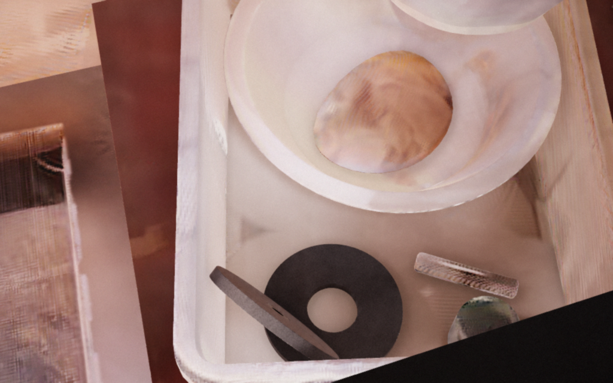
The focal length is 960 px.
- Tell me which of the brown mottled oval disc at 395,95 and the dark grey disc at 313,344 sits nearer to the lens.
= dark grey disc
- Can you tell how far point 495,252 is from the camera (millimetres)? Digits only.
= 1059
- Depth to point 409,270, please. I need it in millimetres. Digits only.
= 1047
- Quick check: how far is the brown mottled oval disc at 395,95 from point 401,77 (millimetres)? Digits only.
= 26
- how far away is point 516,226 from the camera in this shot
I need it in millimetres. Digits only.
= 1075
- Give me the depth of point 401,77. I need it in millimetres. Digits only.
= 1118
